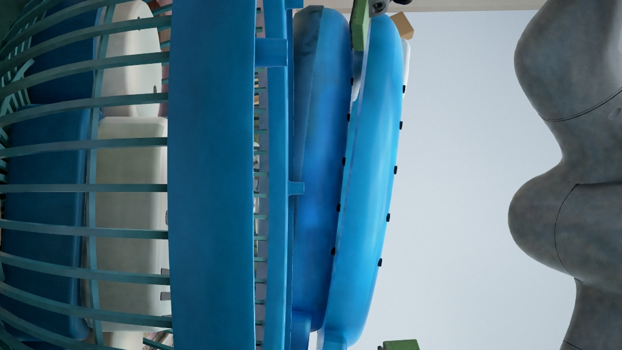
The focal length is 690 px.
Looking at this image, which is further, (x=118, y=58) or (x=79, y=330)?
(x=79, y=330)

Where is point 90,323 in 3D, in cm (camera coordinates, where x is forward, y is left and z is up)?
(26.4, 8.4, -5.6)

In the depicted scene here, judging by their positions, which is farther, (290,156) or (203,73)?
(290,156)

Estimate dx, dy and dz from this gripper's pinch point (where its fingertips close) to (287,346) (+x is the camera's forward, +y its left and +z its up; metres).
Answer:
(0.247, 0.002, -0.053)

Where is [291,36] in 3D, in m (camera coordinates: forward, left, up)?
(0.422, 0.012, 0.084)

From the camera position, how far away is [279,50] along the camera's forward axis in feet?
0.589

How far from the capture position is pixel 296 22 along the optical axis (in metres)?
0.508

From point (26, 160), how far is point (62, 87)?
37 mm

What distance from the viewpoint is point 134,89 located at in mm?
292

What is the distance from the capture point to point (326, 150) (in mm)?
452

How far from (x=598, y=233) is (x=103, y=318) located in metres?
0.542

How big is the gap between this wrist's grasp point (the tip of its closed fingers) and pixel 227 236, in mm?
34

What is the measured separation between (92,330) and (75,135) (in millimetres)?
77

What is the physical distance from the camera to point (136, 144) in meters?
0.192

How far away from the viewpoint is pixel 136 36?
294 millimetres

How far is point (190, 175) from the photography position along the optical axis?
167 millimetres

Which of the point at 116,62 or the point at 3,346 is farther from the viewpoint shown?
the point at 3,346

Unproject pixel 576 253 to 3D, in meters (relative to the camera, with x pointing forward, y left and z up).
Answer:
(0.663, -0.253, -0.075)

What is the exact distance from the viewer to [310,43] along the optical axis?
1.574ft

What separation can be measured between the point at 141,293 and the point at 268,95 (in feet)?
0.584

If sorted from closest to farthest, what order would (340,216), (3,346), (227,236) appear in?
(227,236)
(3,346)
(340,216)

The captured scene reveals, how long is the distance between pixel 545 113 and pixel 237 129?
56.9cm

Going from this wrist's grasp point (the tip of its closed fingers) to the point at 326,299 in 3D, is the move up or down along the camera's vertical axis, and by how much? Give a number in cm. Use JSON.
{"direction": "down", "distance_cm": 4.3}

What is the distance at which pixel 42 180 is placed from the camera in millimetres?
261

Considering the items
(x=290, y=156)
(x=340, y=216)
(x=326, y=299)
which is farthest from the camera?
(x=340, y=216)

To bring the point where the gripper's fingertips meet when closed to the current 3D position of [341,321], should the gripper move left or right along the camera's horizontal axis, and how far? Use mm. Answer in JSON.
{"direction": "right", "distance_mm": 33}

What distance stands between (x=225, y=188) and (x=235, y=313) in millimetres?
31
